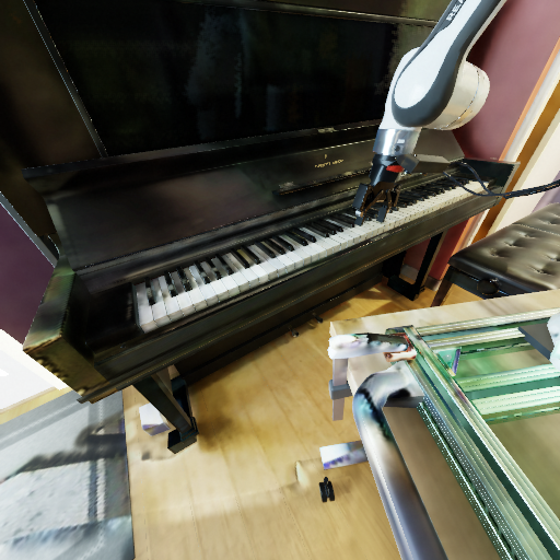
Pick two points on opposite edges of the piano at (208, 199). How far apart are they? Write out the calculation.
True size ≈ 19.6 cm
Endpoints: (201, 144), (213, 230)
Size in the image = √((213 - 201)² + (230 - 144)²) = 87 px
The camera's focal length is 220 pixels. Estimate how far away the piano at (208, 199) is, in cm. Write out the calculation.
Depth = focal length · true size / size in the image = 220 · 19.6 / 87 = 49.6 cm
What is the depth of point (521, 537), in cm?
15.9
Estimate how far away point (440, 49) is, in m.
0.322
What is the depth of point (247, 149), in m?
0.559
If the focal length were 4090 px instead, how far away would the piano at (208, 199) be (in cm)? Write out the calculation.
Depth = focal length · true size / size in the image = 4090 · 19.6 / 87 = 921.4 cm
